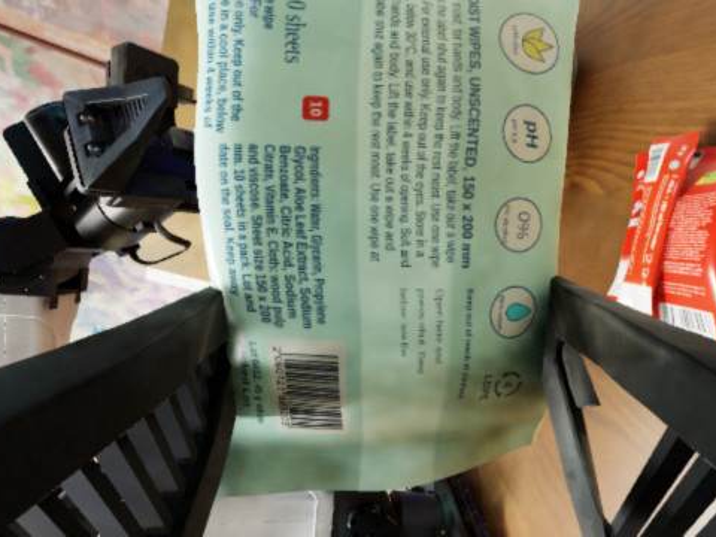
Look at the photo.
Of the point at x=482, y=67 and the point at x=542, y=464, the lower depth value goes to the point at x=482, y=67.
Relative to the camera, the point at x=439, y=75 sits at a depth of 3 inches.
The distance between the lens and the point at x=452, y=264 is 3 inches.
Comparing the point at x=671, y=299 and the point at x=566, y=120, the smaller distance from the camera belongs to the point at x=566, y=120.
The estimated depth of the point at x=394, y=318 from the camera is 3 inches.
The distance of the point at x=671, y=299 from the point at x=452, y=264 is about 12 inches.
